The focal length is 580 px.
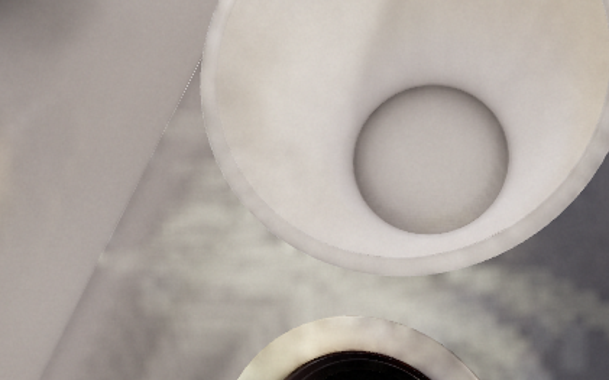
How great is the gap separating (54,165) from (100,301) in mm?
72

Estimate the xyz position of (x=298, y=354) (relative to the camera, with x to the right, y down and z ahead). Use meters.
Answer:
(-0.002, 0.066, 0.231)

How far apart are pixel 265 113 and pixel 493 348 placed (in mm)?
129

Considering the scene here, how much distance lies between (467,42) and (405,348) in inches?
4.49

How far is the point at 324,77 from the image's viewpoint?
0.613ft

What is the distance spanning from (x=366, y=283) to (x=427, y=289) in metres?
0.024

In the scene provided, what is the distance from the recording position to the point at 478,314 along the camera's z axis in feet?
0.719

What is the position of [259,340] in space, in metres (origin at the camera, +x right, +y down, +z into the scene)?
(-0.018, 0.062, 0.238)

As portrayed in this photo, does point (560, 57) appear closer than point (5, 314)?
Yes

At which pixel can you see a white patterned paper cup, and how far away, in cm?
(405, 77), 21.9 cm

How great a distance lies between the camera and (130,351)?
0.796 feet

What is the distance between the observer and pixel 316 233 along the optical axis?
0.130 metres

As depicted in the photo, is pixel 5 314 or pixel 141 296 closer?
pixel 5 314

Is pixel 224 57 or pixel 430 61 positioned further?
pixel 430 61

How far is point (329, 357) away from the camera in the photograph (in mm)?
240

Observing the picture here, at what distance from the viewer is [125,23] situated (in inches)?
7.98

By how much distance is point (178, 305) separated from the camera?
0.243 m

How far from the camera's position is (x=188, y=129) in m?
0.251
